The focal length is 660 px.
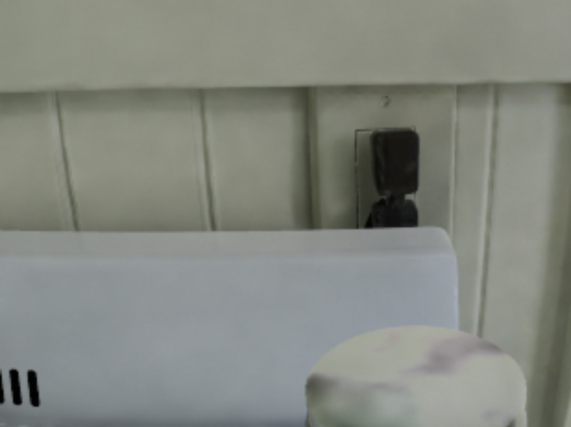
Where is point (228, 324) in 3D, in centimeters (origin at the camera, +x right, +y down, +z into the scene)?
(-3.0, 5.6, 33.3)

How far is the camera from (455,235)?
0.394 m

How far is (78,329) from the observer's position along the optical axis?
1.102 feet

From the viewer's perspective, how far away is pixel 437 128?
1.168 ft

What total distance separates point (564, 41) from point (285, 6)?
153 mm

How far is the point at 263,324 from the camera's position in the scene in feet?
1.092

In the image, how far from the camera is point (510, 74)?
0.332 metres

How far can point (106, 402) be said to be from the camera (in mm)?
335

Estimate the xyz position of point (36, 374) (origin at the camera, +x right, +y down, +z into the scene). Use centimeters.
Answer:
(-13.6, 8.9, 33.6)

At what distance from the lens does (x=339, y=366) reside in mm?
128

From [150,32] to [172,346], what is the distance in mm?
159

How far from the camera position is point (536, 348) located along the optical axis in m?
0.434

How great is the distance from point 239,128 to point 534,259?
0.673 feet
